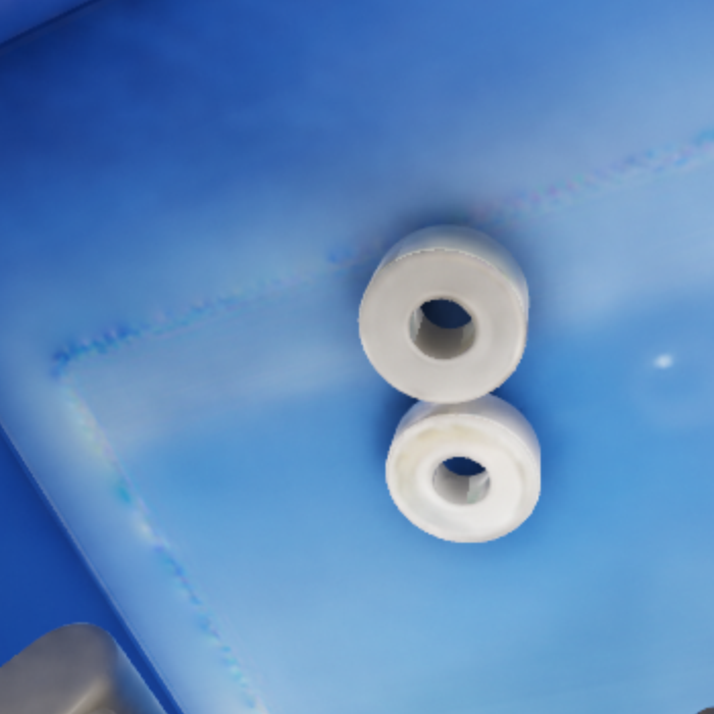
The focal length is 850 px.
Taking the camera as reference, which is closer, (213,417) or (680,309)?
(680,309)

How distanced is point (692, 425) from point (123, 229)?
144mm

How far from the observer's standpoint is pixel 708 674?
231 mm

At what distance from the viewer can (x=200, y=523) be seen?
0.791ft

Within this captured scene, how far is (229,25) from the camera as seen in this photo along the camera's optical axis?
0.597ft

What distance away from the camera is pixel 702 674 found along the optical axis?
23.1 cm

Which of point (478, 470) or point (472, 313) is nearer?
point (472, 313)

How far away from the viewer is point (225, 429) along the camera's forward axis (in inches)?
8.89

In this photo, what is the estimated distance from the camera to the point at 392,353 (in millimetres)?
187

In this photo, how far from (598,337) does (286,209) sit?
78mm

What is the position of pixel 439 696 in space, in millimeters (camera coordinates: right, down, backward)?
(25, 101, -253)

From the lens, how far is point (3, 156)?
20.5cm

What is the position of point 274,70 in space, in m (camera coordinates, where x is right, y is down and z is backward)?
(-0.018, -0.062, -0.184)

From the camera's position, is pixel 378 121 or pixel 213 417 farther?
pixel 213 417

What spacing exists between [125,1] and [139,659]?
188 millimetres

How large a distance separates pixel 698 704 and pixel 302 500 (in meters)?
0.125

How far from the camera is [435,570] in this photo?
233 millimetres
